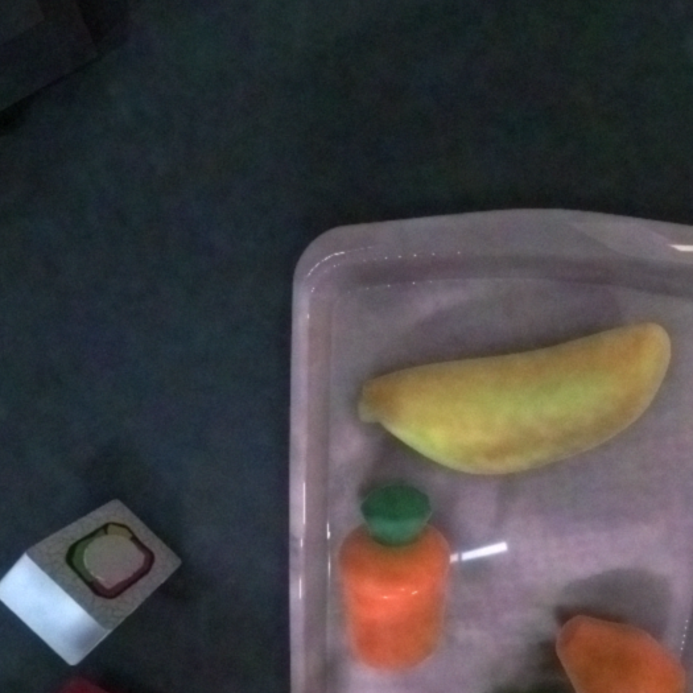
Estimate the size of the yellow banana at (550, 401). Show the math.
Physical size ≈ 7.2 cm
Opposite edges: (392, 433), (662, 380)
Size in the image = sqrt((662 - 392)^2 + (433 - 380)^2) = 275 px
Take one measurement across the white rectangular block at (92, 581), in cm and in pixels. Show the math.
Physical size ≈ 3.7 cm
Opposite edges: (48, 537), (127, 616)
Size in the image = sqrt((127 - 48)^2 + (616 - 537)^2) = 112 px
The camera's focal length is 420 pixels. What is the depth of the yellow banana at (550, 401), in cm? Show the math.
Distance from the camera = focal length * physical size / size in the image = 420 * 7.2 / 275 = 11.0 cm
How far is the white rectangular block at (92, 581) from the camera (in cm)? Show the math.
Distance from the camera = focal length * physical size / size in the image = 420 * 3.7 / 112 = 13.9 cm
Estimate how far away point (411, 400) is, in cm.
11.4
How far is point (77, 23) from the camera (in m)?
0.119
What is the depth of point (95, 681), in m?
0.185
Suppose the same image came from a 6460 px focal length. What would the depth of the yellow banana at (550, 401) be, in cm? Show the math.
Distance from the camera = focal length * physical size / size in the image = 6460 * 7.2 / 275 = 169.1 cm
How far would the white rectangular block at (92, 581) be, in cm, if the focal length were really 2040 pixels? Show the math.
Distance from the camera = focal length * physical size / size in the image = 2040 * 3.7 / 112 = 67.4 cm
